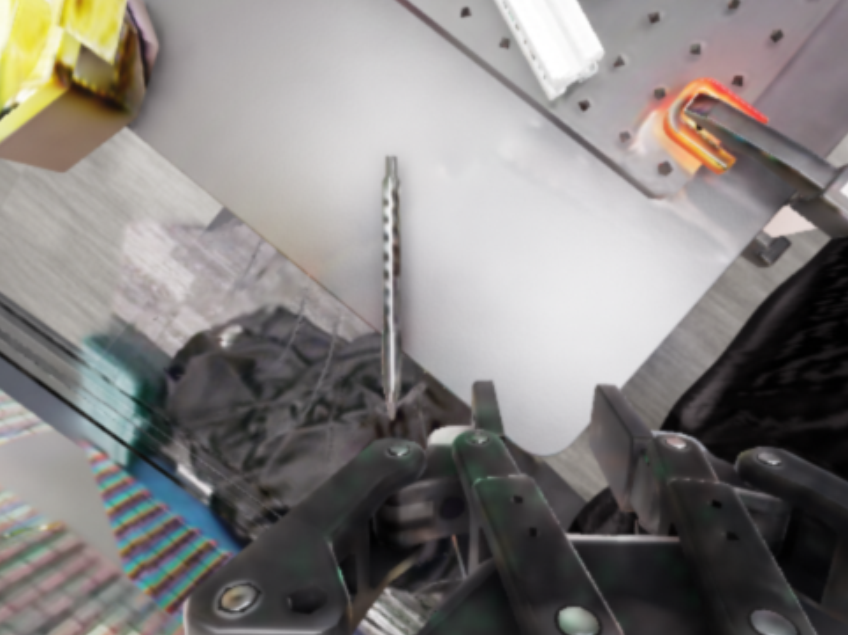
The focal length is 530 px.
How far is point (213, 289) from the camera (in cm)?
121.8
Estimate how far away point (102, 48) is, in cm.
26.3
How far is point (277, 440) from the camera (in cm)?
123.1
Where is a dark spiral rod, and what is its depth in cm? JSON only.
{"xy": [389, 182], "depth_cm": 28.4}
